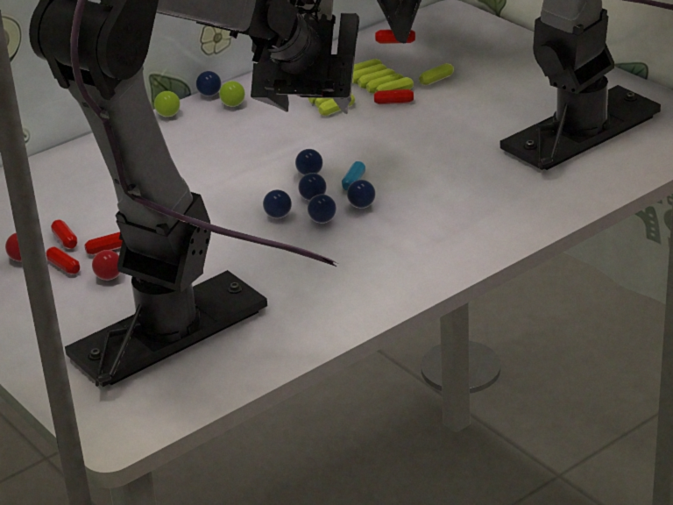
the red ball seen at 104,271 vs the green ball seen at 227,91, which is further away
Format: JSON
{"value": "green ball"}

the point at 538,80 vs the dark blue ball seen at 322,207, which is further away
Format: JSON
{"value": "point at 538,80"}

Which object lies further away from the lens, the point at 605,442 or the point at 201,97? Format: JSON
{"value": "point at 605,442"}

